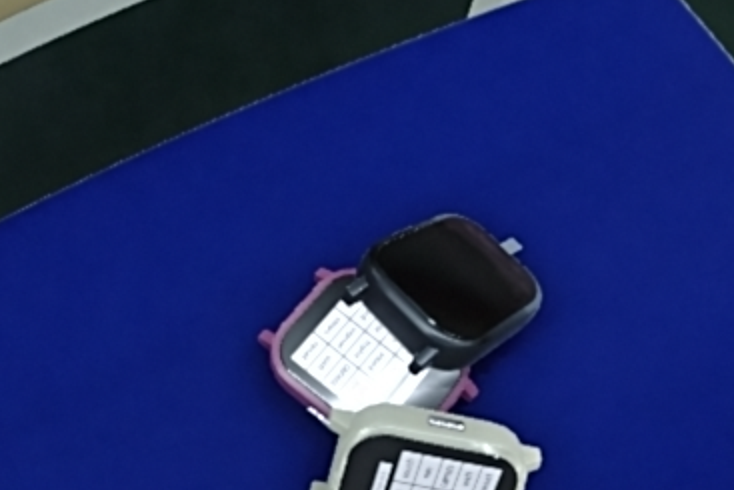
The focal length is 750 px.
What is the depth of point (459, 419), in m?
0.181
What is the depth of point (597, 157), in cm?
25.5
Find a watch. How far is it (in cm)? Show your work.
Pixel: (427, 273)
Edges: (392, 234), (499, 344)
Size in the image = sqrt((499 - 392)**2 + (344 - 234)**2) = 153 px
True size ~ 4.2 cm
Distance = focal length * true size / size in the image = 750 * 4.2 / 153 = 20.6 cm
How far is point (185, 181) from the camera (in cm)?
23.2
